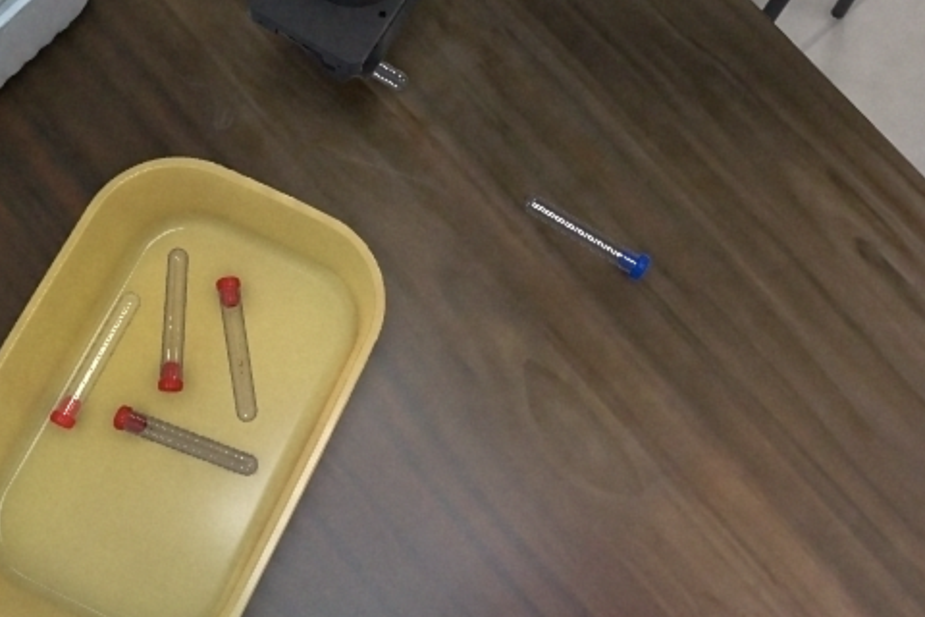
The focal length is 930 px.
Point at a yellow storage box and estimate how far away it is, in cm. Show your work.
Position in the image: (0, 504)
Edges: (2, 347), (300, 496)
Apparent size = sqrt((300 - 2)^2 + (496 - 347)^2) = 333 px
Actual size: about 16.3 cm
Distance = focal length * actual size / apparent size = 930 * 16.3 / 333 = 45.5 cm
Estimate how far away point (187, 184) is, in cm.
50.5
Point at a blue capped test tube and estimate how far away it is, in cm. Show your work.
Position in the image: (575, 228)
Edges: (524, 197), (635, 264)
Apparent size = sqrt((635 - 524)^2 + (264 - 197)^2) = 130 px
Actual size: about 7.5 cm
Distance = focal length * actual size / apparent size = 930 * 7.5 / 130 = 53.7 cm
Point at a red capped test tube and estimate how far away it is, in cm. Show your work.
Position in the image: (81, 392)
Edges: (65, 414), (134, 293)
Apparent size = sqrt((134 - 65)^2 + (414 - 293)^2) = 139 px
Actual size: about 7.4 cm
Distance = focal length * actual size / apparent size = 930 * 7.4 / 139 = 49.5 cm
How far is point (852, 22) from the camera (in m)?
1.45
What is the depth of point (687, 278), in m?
0.56
